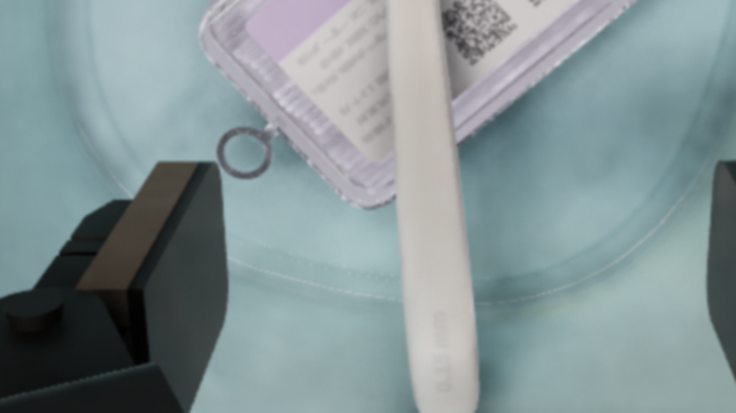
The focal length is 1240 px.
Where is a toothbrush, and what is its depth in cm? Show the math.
Pixel: (449, 374)
Endpoints: (390, 111), (451, 106)
Apparent size = √((451 − 390)² + (111 − 106)²) = 61 px
Physical size ≈ 1.3 cm
Depth = focal length × physical size / apparent size = 1240 × 1.3 / 61 = 26.4 cm
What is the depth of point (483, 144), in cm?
29.8
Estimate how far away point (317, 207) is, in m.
0.301
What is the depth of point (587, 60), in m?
0.292
